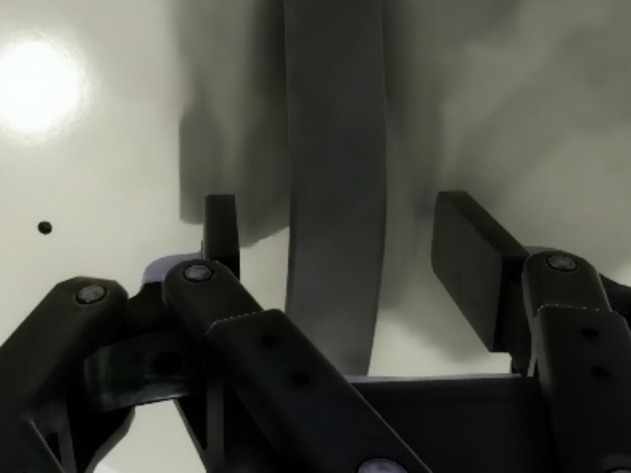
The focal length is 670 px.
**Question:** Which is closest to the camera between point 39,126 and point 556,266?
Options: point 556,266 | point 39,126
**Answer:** point 556,266

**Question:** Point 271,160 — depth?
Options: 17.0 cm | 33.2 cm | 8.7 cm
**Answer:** 17.0 cm

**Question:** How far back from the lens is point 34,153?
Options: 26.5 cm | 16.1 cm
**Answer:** 16.1 cm

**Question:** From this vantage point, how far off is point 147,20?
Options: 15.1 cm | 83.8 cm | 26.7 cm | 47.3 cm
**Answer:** 15.1 cm

